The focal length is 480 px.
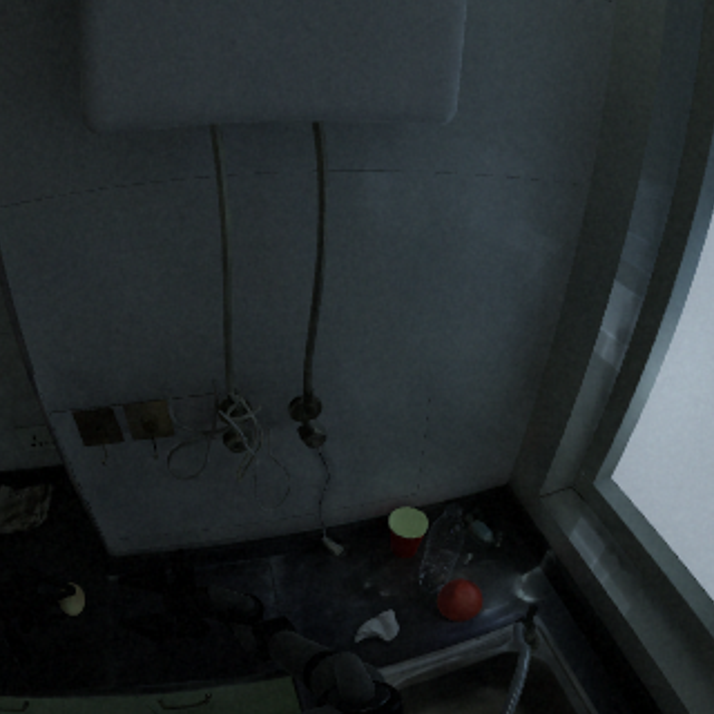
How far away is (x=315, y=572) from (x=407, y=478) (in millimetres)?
254

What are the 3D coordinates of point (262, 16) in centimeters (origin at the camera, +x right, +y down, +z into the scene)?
(-8.0, -28.0, 32.1)

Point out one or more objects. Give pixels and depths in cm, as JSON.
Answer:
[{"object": "clear plastic bottle", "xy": [447, 538], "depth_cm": 72.3}, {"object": "red paper cup", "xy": [402, 538], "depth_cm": 84.2}, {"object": "red tomato", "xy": [460, 599], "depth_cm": 73.9}]

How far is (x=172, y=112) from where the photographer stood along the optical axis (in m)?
0.345

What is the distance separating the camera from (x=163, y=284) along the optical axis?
560 mm

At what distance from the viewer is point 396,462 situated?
33.45 inches

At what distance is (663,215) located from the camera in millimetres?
602

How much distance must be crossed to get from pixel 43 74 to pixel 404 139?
438 millimetres

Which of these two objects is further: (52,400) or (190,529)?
(190,529)

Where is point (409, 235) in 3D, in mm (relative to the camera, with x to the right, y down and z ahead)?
(69, -162, 622)

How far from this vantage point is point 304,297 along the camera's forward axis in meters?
0.628

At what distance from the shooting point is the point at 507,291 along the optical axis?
718mm

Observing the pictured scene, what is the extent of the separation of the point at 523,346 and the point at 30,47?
32.96 inches

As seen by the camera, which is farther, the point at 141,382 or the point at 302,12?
the point at 141,382

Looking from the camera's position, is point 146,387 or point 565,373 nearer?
point 146,387

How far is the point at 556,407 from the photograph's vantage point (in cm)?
81.1

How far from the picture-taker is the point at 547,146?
0.602m

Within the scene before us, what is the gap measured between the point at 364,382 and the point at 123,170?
17.89 inches
